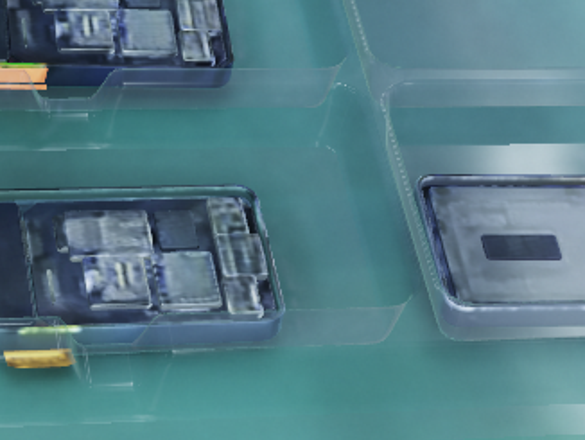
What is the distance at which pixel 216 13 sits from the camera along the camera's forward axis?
0.665 metres

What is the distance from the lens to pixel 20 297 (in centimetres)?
57.3

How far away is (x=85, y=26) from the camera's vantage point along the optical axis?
653mm

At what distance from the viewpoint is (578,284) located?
0.608 meters

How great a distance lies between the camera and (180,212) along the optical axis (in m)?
0.604

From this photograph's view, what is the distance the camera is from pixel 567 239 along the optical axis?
620 mm

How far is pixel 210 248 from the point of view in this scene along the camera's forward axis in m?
0.598

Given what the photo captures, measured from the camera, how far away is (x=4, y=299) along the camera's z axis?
572 mm

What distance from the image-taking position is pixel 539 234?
619 mm
